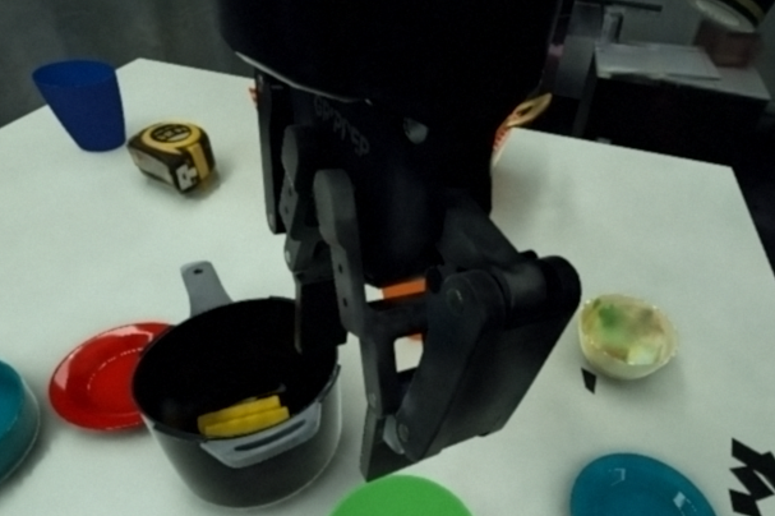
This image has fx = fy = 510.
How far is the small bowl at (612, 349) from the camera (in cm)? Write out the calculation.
Actual size: about 8.3 cm
Edges: (579, 336), (678, 336)
Apparent size = 678 - 579 = 99 px
Depth = focal length * actual size / apparent size = 510 * 8.3 / 99 = 42.8 cm
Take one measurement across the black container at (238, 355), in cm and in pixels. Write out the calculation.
Actual size: about 13.1 cm
Edges: (192, 492), (287, 297)
Apparent size = sqrt((287 - 192)^2 + (492 - 297)^2) = 217 px
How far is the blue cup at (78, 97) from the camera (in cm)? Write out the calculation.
Actual size: about 10.1 cm
Edges: (70, 60), (91, 151)
Apparent size = sqrt((91 - 70)^2 + (151 - 60)^2) = 93 px
Depth = focal length * actual size / apparent size = 510 * 10.1 / 93 = 55.4 cm
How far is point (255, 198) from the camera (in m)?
0.56
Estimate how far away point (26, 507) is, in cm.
31.0
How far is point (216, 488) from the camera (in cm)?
29.2
